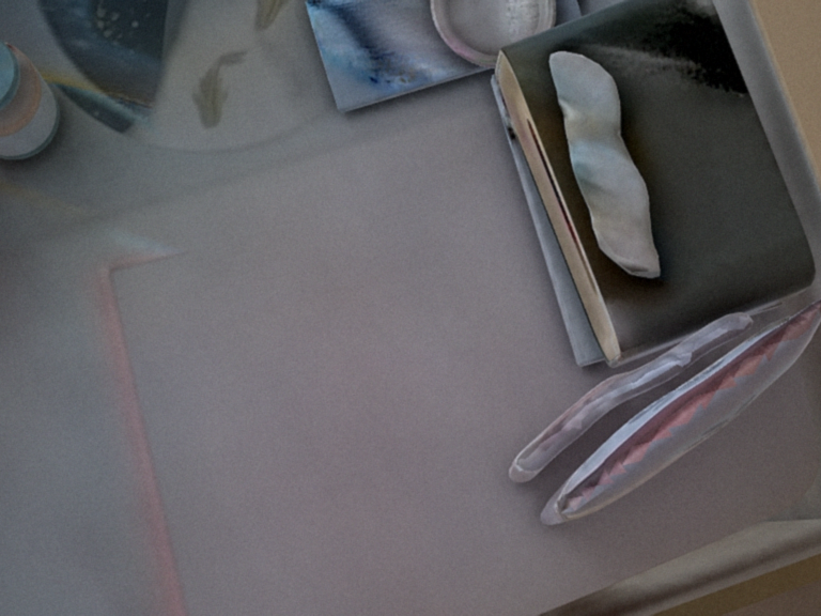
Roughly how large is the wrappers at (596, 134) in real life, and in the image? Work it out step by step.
Physical span ≈ 12.6 cm
Edges: (572, 53), (638, 275)
Span in pixels = √((638 - 572)² + (275 - 53)²) = 232 px
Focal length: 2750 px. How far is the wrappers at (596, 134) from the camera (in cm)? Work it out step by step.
Distance from the camera = focal length × physical span / span in pixels = 2750 × 12.6 / 232 = 149.4 cm
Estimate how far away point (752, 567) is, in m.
1.68
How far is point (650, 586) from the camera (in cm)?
190.2
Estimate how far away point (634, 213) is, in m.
1.50
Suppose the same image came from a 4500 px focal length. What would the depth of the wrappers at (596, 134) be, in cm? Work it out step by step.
Distance from the camera = focal length × physical span / span in pixels = 4500 × 12.6 / 232 = 244.4 cm
